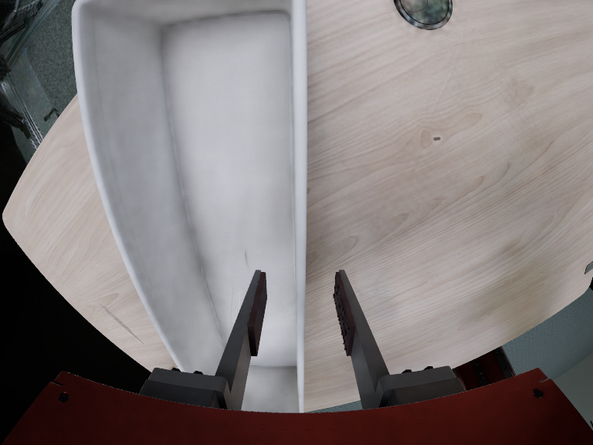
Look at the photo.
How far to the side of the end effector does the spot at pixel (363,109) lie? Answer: right 4.7 centimeters
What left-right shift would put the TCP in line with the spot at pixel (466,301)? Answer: right 21.3 centimeters
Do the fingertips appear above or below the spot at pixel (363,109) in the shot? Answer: below
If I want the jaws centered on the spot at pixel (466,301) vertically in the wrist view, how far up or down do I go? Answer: down 9.6 centimeters
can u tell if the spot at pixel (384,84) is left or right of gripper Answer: right
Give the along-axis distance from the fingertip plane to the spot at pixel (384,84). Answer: 5.1 centimeters
